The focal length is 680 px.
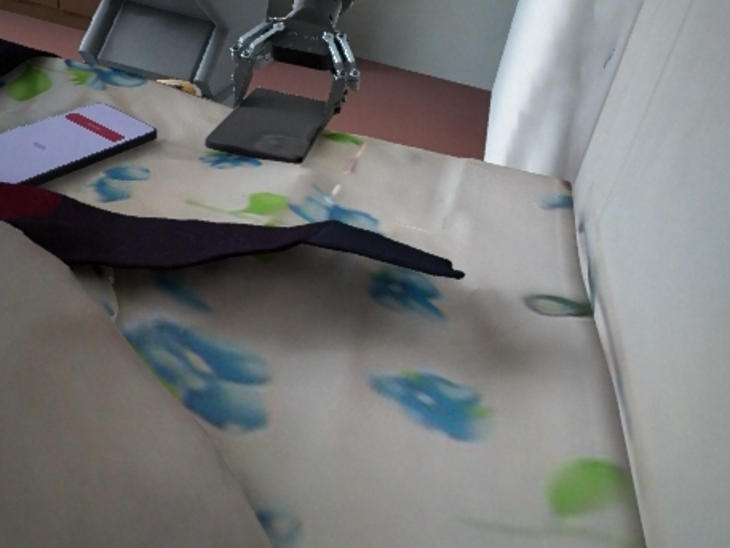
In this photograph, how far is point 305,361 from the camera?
394mm

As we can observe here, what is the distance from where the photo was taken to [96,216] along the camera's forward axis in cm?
45.4

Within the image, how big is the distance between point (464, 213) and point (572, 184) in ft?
0.464

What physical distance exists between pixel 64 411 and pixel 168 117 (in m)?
0.455

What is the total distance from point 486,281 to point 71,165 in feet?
1.096

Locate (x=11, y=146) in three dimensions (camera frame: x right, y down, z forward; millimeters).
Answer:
(-279, -102, 546)

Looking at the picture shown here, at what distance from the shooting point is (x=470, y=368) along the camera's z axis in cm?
41.4

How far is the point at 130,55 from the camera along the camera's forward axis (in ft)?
3.419

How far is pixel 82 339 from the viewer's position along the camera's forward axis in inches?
11.39

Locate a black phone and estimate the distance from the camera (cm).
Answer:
[249,122], 63.9 cm

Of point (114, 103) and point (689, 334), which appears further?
point (114, 103)

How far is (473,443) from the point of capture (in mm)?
355

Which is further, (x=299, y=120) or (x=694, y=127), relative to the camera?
(x=299, y=120)

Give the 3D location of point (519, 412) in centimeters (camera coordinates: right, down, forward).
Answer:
(8.4, 7.5, 37.0)

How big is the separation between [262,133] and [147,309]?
27.4 cm

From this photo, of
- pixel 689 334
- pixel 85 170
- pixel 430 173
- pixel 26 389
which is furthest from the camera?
pixel 430 173

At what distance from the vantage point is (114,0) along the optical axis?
105.9cm

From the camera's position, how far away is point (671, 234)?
0.352m
